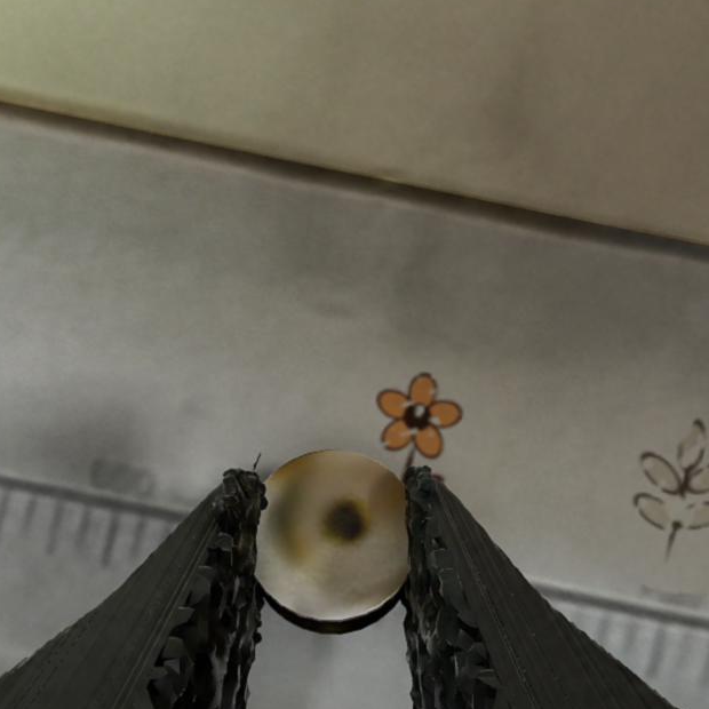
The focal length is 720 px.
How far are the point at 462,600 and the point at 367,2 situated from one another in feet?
0.350

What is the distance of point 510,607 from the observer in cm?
6.2

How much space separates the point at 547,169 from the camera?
12.9cm

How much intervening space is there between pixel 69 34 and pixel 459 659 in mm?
123

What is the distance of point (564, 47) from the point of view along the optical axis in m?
0.128

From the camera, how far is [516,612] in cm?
6.1

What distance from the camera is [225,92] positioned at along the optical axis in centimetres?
12.9

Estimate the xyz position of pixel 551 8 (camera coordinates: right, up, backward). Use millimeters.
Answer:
(35, 62, -128)

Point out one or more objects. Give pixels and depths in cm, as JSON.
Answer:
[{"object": "metal bobbin", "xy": [332, 572], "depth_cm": 9.3}]

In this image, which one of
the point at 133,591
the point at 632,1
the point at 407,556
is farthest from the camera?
the point at 632,1

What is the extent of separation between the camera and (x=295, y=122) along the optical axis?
0.422 feet

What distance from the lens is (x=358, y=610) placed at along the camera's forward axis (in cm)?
9.1

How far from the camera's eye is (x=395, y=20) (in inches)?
5.06

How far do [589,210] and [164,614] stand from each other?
0.102 metres

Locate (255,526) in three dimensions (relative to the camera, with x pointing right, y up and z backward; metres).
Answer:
(-0.013, -0.022, -0.092)

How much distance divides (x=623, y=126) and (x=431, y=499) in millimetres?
81

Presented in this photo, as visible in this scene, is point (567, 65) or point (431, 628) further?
point (567, 65)

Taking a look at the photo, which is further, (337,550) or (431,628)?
(337,550)
